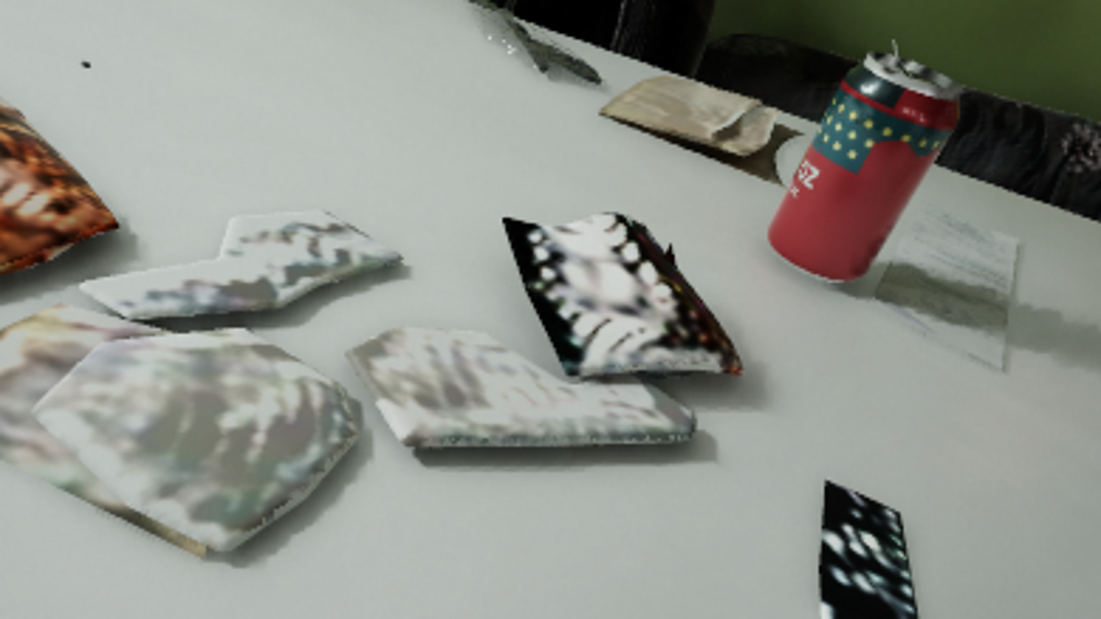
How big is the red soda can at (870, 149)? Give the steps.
Physical size ≈ 13.3 cm
Opposite edges: (799, 270), (921, 65)
Size in pixels = √((921 - 799)² + (270 - 65)²) = 239 px
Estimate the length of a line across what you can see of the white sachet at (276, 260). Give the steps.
Physical size ≈ 11.1 cm
Opposite edges: (133, 272), (391, 251)
Size in pixels = √((391 - 133)² + (272 - 251)²) = 259 px
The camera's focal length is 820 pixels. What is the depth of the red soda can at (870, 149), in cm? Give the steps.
Depth = focal length × physical size / size in pixels = 820 × 13.3 / 239 = 45.6 cm
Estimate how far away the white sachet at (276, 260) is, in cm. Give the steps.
Depth = focal length × physical size / size in pixels = 820 × 11.1 / 259 = 35.1 cm
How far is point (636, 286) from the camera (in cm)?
37.3
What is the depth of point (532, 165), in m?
0.523
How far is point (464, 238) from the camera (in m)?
0.423
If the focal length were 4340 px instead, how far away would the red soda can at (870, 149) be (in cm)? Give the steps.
Depth = focal length × physical size / size in pixels = 4340 × 13.3 / 239 = 241.5 cm
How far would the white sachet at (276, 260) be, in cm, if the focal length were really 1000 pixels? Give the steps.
Depth = focal length × physical size / size in pixels = 1000 × 11.1 / 259 = 42.9 cm
